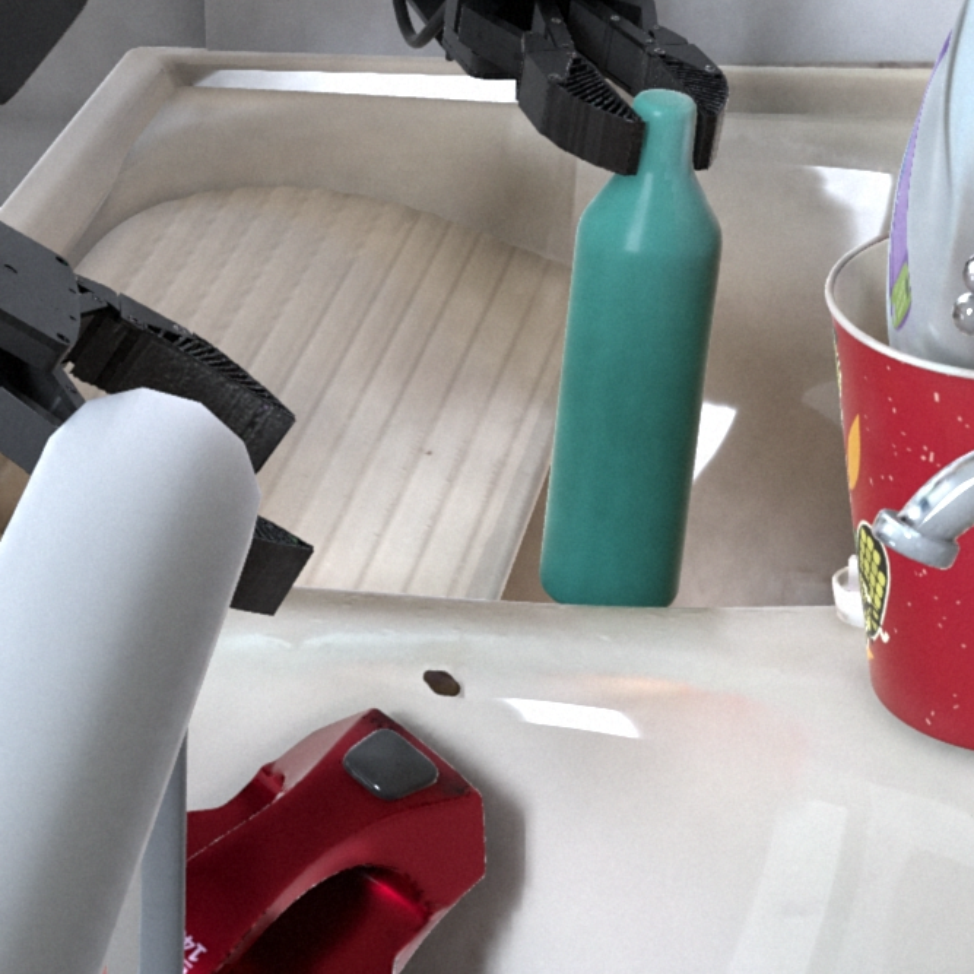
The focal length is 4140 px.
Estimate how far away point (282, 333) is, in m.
2.02
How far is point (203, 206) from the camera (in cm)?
214.5
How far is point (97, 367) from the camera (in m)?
1.42
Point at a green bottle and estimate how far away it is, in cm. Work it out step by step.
Position in the image: (631, 510)
Edges: (565, 341), (708, 357)
Apparent span = √((708 - 565)² + (357 - 341)²) = 144 px
Physical span ≈ 6.3 cm
Distance = focal length × physical span / apparent span = 4140 × 6.3 / 144 = 181.1 cm
